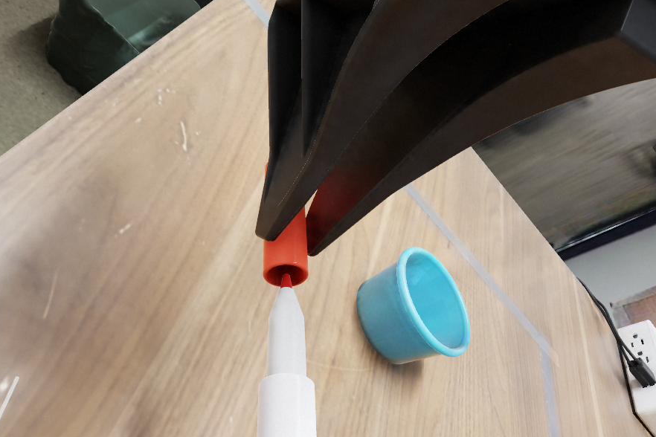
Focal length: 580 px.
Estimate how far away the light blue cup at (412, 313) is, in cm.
35.5
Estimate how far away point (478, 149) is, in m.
1.992
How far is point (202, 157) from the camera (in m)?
0.347
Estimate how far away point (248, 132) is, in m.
0.394
